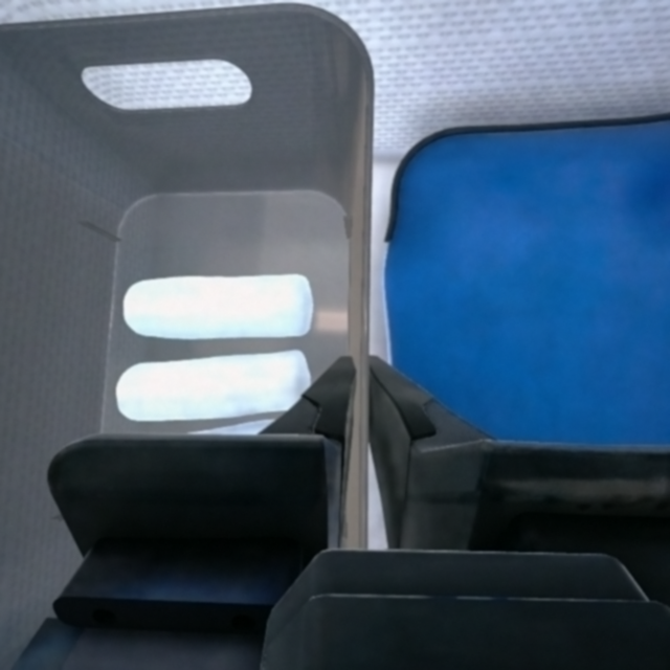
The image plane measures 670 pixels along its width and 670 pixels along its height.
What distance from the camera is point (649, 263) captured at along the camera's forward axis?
0.132 metres

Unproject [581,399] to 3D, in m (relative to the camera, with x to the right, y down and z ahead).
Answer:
(0.093, 0.024, 0.132)

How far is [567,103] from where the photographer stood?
0.549 ft

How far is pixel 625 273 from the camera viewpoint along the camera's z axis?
0.133m

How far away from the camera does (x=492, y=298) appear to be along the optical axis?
141mm

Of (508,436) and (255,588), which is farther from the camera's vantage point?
(508,436)

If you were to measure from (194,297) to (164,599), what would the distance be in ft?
0.407

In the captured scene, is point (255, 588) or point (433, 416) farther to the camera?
point (433, 416)

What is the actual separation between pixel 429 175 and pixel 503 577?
170 mm

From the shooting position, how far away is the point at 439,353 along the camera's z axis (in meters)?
0.147

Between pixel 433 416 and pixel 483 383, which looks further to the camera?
pixel 483 383

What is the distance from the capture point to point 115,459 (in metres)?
0.035

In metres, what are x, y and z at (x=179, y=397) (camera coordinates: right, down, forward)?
(-0.062, 0.025, 0.139)

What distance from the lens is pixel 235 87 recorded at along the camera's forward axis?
16.7 cm

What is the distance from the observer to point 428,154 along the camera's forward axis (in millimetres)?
166

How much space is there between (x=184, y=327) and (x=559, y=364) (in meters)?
0.150

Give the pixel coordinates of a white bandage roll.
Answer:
(178, 310)

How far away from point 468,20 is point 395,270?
9.6 cm
